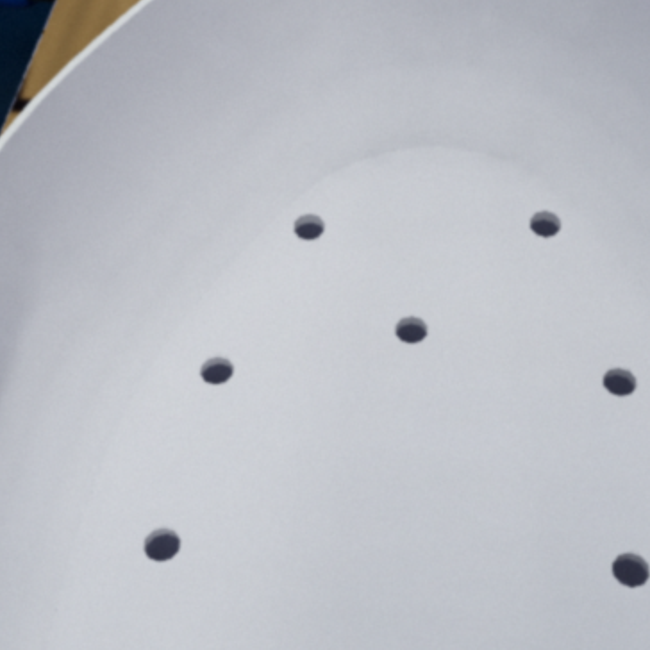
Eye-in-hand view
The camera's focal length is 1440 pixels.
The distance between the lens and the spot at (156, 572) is 12.6 centimetres.
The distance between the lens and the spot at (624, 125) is 14.6 centimetres.
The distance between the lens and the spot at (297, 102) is 15.0 centimetres.
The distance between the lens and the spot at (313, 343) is 14.0 centimetres.
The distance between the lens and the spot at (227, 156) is 14.7 centimetres.
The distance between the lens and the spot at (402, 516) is 12.8 centimetres.
